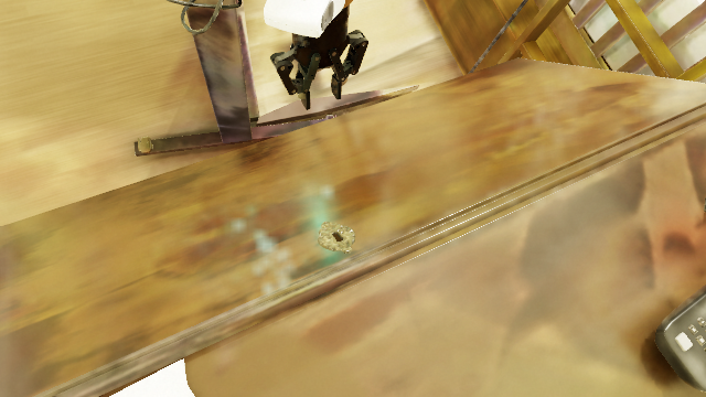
Between the surface at <42, 356> and the surface at <298, 120>, the more distant from the lens is the surface at <298, 120>.
Of the surface at <385, 20> and the surface at <549, 70>, the one nearer the lens is the surface at <549, 70>.
From the viewpoint of this photo, the surface at <207, 84> is 106.1 cm away.
In the depth comparison of the surface at <451, 246> and the surface at <64, 105>, the closer one is the surface at <451, 246>.
In the real scene, the surface at <64, 105> and the surface at <42, 356> are separated by 142.3 cm, point to point.
Measured in 3D, the distance from the surface at <207, 84> to the surface at <385, 20> is 98.5 cm.
The distance of the surface at <451, 246> from the surface at <298, 120> is about 127.7 cm.
